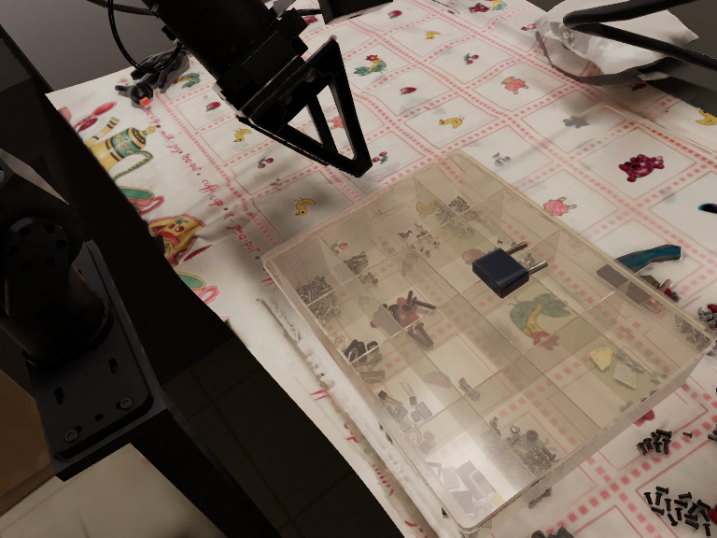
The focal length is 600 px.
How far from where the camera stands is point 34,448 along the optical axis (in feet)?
4.031

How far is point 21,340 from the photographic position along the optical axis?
413mm

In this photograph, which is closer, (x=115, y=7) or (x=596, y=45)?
(x=115, y=7)

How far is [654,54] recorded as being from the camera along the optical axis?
53.6 cm

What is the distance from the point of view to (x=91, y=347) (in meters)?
0.436

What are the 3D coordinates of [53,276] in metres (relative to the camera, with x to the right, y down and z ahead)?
(-0.194, 0.004, 0.380)

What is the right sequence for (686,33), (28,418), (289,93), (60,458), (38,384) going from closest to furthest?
(289,93), (60,458), (38,384), (686,33), (28,418)

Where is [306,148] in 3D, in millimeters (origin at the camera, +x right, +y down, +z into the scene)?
(-32, -75, 371)

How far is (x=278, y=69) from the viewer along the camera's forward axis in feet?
1.167

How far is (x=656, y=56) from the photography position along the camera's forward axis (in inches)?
21.17

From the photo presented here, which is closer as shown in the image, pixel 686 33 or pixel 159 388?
pixel 159 388

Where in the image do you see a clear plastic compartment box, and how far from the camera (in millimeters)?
(433,383), 328 millimeters

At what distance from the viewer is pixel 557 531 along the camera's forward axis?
1.031 feet

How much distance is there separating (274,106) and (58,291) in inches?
7.33

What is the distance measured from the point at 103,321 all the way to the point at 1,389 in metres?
0.820

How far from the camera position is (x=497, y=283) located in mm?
354

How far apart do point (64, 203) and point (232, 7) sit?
0.159 m

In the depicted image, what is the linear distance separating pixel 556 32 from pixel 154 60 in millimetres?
450
